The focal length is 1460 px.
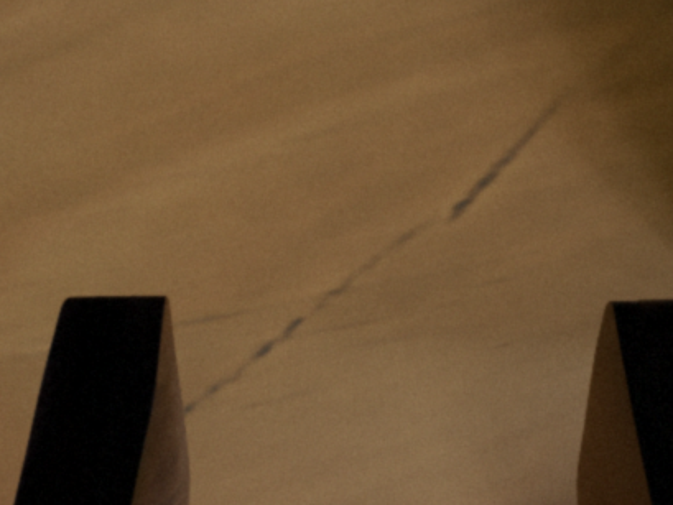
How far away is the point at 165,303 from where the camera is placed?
95 mm

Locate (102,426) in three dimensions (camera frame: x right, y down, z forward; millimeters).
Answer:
(-14, 10, 88)

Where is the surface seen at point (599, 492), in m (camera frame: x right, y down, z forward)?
(0.018, 0.016, 0.100)

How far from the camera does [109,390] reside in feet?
0.297

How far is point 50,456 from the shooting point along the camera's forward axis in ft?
0.287

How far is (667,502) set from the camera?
0.273 ft

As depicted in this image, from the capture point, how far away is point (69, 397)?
9.1 centimetres

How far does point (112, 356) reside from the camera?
0.303 ft

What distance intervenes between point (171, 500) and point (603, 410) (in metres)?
0.029

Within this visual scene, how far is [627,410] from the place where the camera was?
0.089 meters

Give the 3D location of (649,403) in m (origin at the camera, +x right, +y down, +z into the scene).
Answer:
(0.019, 0.009, 0.088)

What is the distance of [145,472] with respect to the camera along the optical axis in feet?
0.286

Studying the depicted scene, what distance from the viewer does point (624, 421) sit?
0.296 ft
